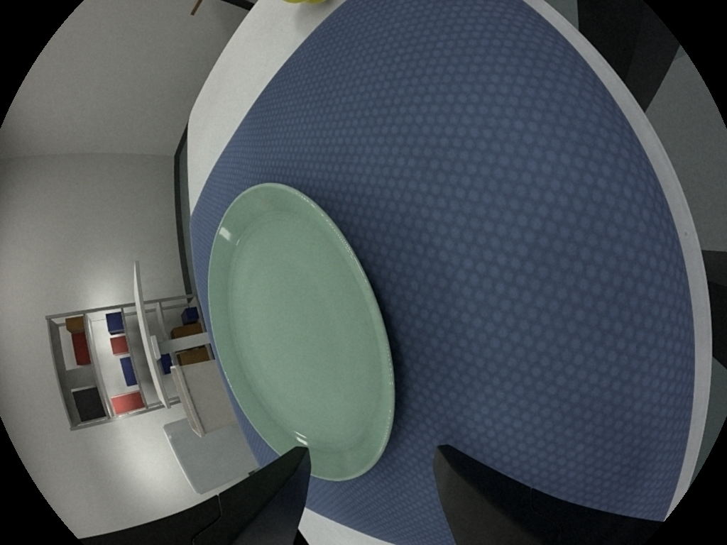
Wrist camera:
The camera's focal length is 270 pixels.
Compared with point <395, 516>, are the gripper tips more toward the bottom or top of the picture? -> Top.
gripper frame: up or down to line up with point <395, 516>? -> Down.
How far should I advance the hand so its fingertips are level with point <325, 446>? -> Around 3.0 inches.
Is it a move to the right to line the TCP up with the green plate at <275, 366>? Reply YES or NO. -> NO.
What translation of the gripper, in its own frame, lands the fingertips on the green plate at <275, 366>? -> Left 2.7 inches; down 1.1 inches; forward 4.5 inches.
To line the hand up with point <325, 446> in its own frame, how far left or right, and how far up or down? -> Left 1.1 inches; down 2.8 inches.
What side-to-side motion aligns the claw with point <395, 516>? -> Right 0.8 inches.
